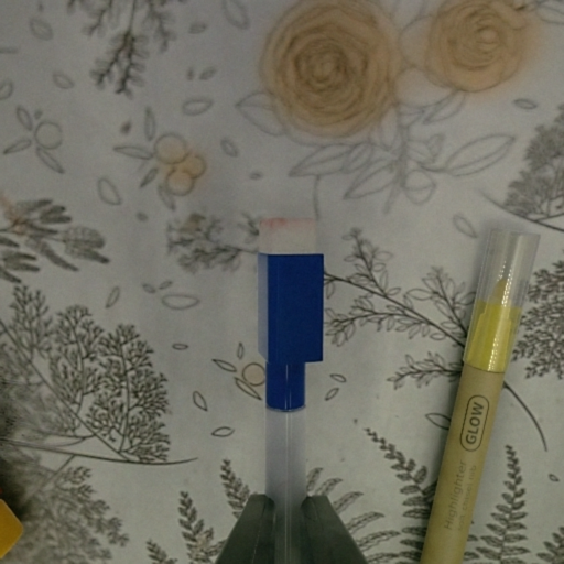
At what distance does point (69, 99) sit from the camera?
0.146m

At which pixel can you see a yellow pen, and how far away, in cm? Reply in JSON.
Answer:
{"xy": [468, 466], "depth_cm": 14.2}

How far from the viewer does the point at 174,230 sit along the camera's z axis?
0.489 feet

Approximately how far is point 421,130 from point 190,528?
14.4 cm

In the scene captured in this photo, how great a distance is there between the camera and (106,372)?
15.6cm

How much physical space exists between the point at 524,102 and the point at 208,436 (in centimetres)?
13.7

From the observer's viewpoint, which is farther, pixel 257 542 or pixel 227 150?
pixel 227 150

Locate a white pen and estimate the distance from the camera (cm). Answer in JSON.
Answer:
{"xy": [284, 431], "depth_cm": 10.4}

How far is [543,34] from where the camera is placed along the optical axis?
0.448 ft

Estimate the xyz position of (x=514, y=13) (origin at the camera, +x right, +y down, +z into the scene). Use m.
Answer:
(0.064, -0.074, 0.136)

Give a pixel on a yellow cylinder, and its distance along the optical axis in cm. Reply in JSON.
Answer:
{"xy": [487, 350], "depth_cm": 13.7}

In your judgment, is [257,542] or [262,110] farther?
[262,110]

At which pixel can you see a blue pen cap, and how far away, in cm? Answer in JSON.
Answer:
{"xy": [290, 323], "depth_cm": 10.0}

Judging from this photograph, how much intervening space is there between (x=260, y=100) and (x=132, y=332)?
0.262 ft

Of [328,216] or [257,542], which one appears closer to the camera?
[257,542]

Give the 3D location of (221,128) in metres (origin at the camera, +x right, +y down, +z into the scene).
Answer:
(-0.018, -0.045, 0.144)

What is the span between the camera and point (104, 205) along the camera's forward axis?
0.489 ft

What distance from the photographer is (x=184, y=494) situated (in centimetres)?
16.0

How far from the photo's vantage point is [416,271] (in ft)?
0.482

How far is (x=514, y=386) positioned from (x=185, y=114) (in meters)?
0.128

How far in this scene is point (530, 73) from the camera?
138 millimetres
